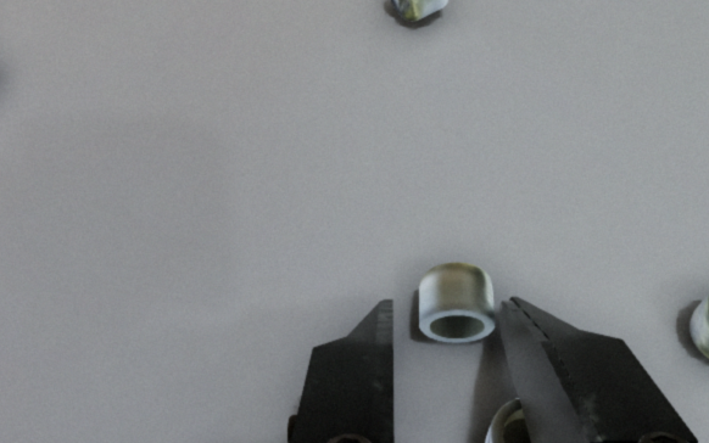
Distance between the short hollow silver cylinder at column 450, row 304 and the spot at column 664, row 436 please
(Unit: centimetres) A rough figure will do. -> It's about 6 cm.
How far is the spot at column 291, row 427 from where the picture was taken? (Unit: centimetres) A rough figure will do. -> About 9 cm from the camera.
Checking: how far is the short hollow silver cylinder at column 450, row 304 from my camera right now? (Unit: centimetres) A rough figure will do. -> Roughly 12 cm from the viewpoint.
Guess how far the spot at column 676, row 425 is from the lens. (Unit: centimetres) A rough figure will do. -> Maybe 8 cm.
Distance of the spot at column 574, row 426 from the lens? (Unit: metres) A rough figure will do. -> Maybe 0.08 m.
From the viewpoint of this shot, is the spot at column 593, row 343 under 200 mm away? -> yes
